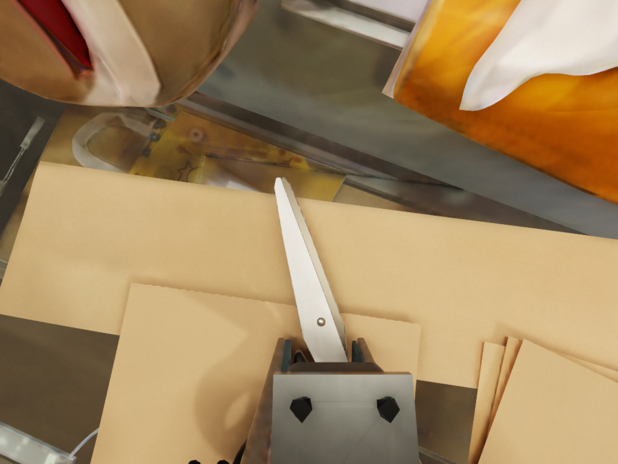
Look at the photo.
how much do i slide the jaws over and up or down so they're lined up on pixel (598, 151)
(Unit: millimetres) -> 147 millimeters to the right and 109 millimeters up
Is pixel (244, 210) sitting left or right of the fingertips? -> left
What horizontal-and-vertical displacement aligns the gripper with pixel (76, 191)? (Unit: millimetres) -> 169 millimeters to the left and 87 millimeters up
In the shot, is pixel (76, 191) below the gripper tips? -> no
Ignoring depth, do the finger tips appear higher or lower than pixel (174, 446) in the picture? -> higher
